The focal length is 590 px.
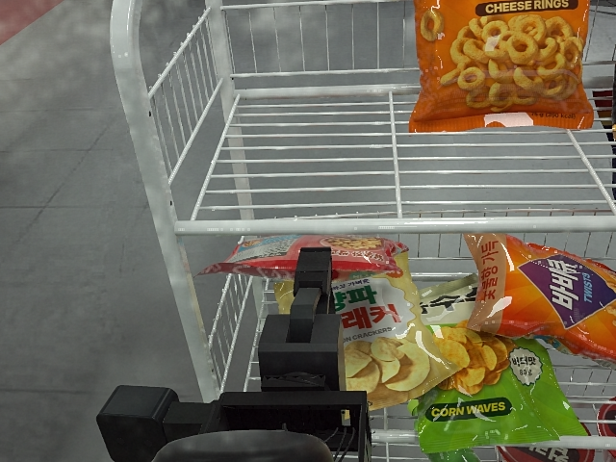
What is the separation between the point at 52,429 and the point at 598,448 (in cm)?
122.8

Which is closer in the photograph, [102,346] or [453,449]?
[453,449]

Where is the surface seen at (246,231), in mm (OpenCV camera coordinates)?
(-47, 0, 455)

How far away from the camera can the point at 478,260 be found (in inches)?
26.63

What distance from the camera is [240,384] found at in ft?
4.760

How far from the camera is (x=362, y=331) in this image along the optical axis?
63.6 cm

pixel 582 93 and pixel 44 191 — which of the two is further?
pixel 44 191

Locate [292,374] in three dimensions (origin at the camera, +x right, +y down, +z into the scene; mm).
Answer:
(-11, 96, 389)

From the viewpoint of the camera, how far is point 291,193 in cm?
210.8

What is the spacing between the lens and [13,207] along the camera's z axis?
7.103 feet

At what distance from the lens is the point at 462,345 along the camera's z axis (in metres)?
0.616

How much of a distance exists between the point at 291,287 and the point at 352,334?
0.133 m

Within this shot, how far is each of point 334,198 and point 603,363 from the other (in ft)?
4.852

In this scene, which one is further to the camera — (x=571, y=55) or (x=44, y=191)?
(x=44, y=191)

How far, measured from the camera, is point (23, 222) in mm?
2081

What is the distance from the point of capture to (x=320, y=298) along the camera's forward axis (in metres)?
0.465

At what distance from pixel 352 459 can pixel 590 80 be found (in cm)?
94.6
